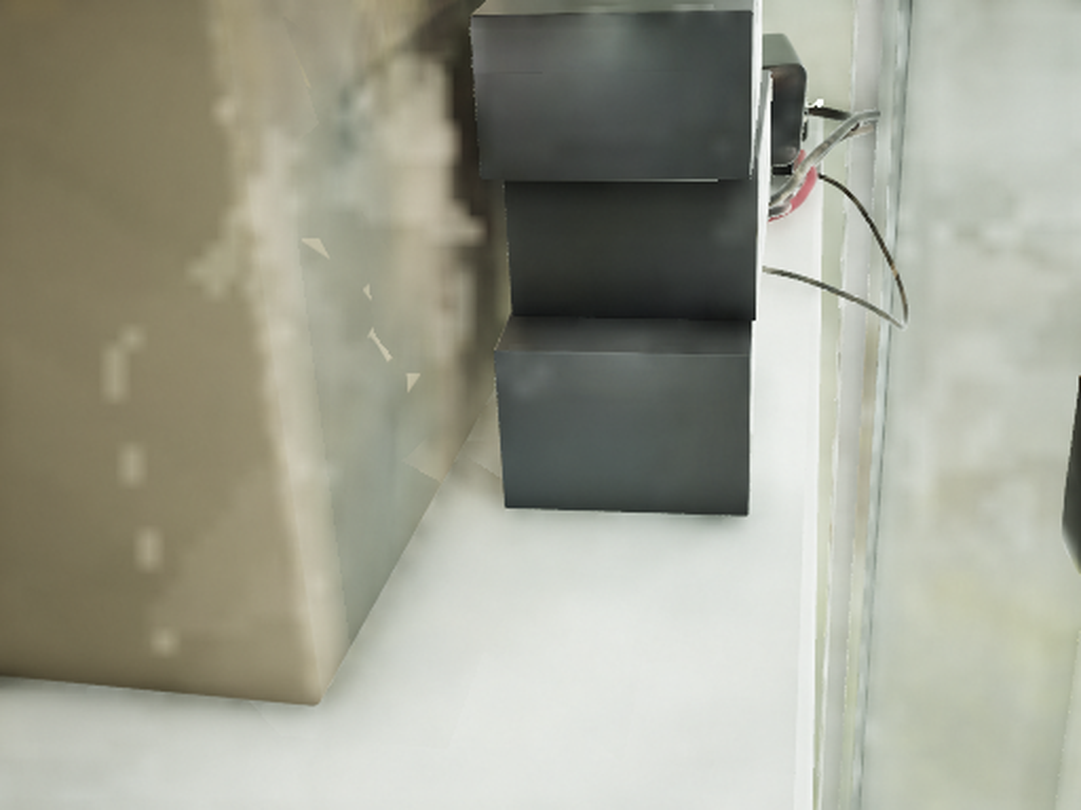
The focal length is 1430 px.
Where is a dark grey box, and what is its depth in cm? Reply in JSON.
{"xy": [556, 431], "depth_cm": 42.2}
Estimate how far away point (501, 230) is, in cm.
51.0
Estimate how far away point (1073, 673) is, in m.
0.838
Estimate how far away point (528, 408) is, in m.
0.420
